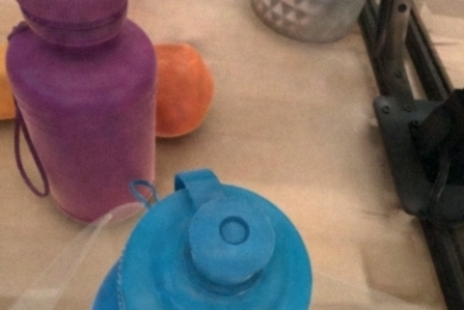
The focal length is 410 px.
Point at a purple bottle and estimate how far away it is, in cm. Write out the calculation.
Location: (100, 141)
Endpoints: (15, 116), (155, 109)
Span in the image = √((155 − 15)² + (116 − 109)²) = 140 px
True span ≈ 7.5 cm
Distance from the camera = focal length × true span / span in the image = 410 × 7.5 / 140 = 22.0 cm
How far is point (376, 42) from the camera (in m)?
0.438
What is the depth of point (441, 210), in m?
0.318
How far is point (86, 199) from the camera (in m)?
0.252
